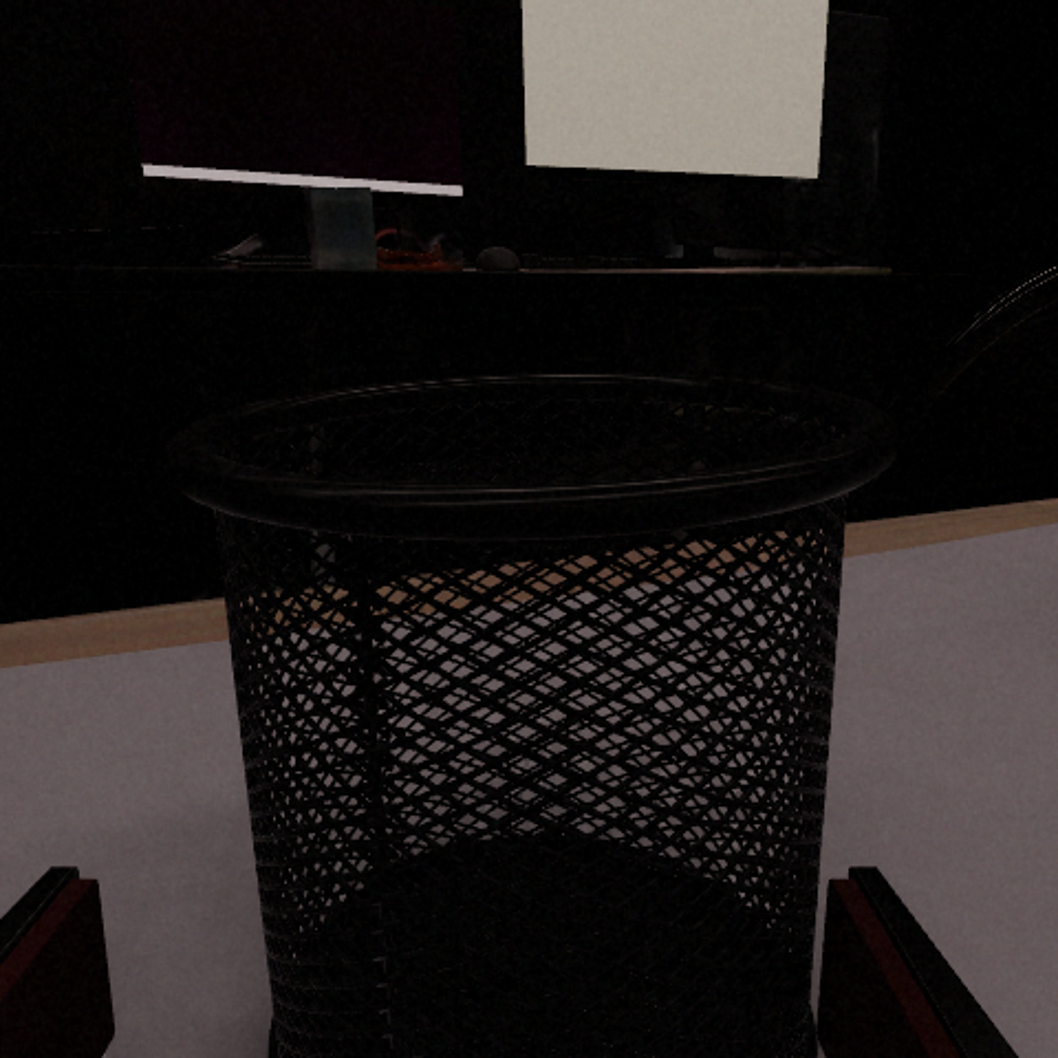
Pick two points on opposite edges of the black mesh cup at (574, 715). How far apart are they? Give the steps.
Real span ≈ 6.9 cm
Endpoints: (238, 715), (830, 715)
Span in the image = 830 - 238 = 592 px
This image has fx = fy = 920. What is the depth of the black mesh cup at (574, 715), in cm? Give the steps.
Depth = focal length × real span / span in the image = 920 × 6.9 / 592 = 10.7 cm
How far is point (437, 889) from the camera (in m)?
0.175
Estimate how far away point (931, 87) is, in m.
1.351
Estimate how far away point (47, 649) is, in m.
0.343
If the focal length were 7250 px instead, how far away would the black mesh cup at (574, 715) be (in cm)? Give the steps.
Depth = focal length × real span / span in the image = 7250 × 6.9 / 592 = 84.5 cm
